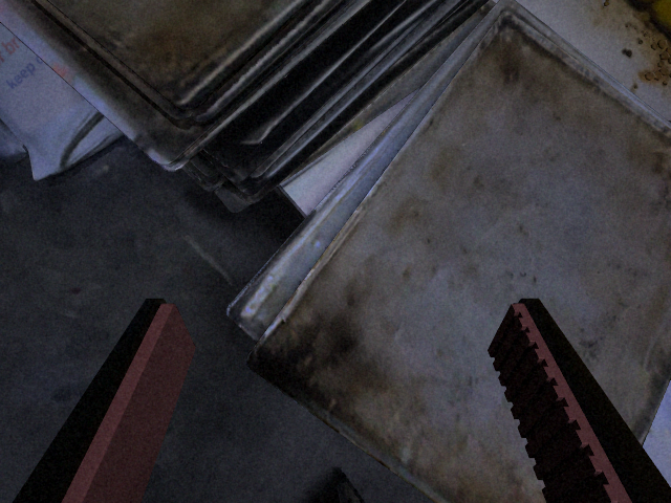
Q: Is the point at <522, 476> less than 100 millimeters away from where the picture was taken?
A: nope
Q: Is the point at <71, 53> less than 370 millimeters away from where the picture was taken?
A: yep
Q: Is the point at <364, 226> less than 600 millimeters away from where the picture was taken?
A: yep
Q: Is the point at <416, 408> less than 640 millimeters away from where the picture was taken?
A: yep
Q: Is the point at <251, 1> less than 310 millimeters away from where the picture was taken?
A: yep
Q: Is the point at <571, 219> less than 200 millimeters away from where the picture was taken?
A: nope
